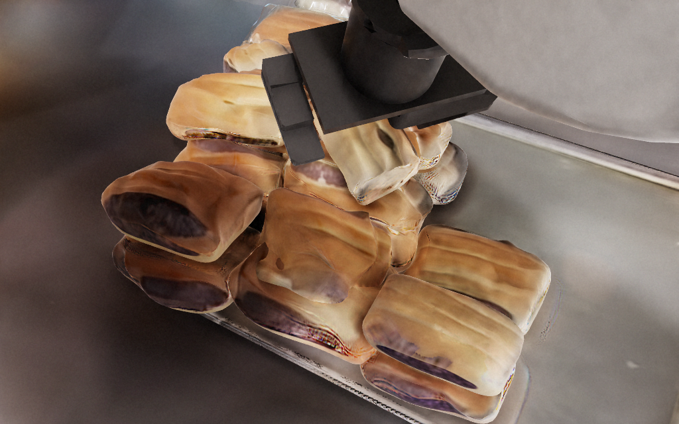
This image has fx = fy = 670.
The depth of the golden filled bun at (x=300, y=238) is 49.8 cm.
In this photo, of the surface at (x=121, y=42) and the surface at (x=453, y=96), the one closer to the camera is the surface at (x=453, y=96).
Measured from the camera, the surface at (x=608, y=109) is 16.8 cm away.
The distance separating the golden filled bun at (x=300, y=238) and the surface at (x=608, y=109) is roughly 34.7 cm.
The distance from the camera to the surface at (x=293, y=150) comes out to 39.4 cm.
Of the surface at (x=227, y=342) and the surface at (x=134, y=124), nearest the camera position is the surface at (x=227, y=342).
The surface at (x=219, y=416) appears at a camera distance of 48.8 cm.
